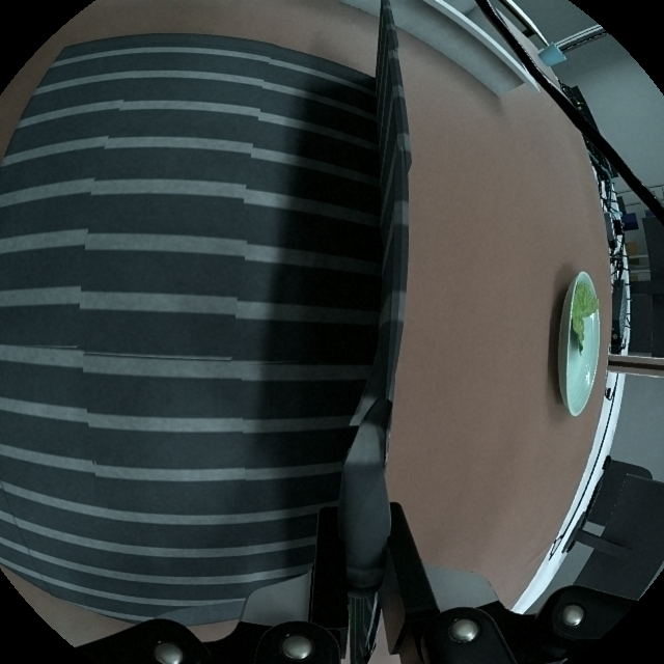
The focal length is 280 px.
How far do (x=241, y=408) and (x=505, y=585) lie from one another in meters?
0.648

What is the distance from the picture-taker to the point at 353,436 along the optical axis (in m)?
0.140

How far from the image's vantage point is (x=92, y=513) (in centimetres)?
8.4

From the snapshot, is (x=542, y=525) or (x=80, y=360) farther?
(x=542, y=525)

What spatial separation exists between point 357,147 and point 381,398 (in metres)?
0.143

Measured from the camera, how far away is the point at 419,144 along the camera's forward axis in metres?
0.167

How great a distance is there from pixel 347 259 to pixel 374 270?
0.016 m

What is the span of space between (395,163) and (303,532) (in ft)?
0.592

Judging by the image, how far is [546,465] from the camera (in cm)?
29.0

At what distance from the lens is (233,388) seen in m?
0.118

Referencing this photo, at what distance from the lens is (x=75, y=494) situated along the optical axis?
0.266ft

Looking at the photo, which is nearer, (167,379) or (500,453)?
(167,379)

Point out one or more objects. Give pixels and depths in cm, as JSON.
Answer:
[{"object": "lettuce", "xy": [583, 302], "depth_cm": 27.0}]

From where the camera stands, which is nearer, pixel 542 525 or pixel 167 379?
pixel 167 379

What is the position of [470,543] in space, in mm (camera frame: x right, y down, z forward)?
(151, 230, 219)

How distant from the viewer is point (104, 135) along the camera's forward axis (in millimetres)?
82

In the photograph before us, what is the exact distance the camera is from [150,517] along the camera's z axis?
3.88 inches

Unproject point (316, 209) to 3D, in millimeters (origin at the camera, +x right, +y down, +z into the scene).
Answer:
(-8, -61, 131)
